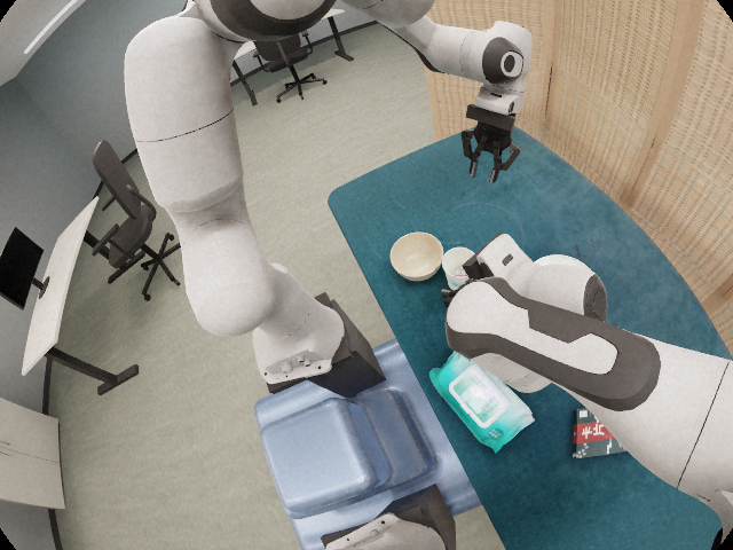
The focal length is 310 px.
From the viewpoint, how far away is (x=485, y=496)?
0.424m

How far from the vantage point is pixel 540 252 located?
2.087 feet

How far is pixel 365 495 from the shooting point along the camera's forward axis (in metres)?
0.549

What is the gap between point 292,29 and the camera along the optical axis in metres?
0.174

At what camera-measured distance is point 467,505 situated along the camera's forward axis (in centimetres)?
67.0

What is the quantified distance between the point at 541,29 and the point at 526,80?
0.735 feet

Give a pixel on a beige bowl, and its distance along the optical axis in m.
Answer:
[423, 260], 0.700 m

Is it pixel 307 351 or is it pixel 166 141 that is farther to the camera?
pixel 307 351

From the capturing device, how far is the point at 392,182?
0.867 m

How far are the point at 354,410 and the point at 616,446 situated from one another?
0.547 metres

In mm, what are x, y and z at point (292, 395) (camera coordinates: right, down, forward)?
(-253, 414, 975)

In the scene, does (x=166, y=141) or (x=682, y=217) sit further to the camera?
(x=682, y=217)

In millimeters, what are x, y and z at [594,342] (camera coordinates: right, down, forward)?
(176, 52, 187)

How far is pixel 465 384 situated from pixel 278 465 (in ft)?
1.307

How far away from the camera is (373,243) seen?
77.1 cm

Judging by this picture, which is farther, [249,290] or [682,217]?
[682,217]

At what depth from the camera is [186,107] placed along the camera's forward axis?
0.660ft

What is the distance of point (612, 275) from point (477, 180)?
0.443 metres
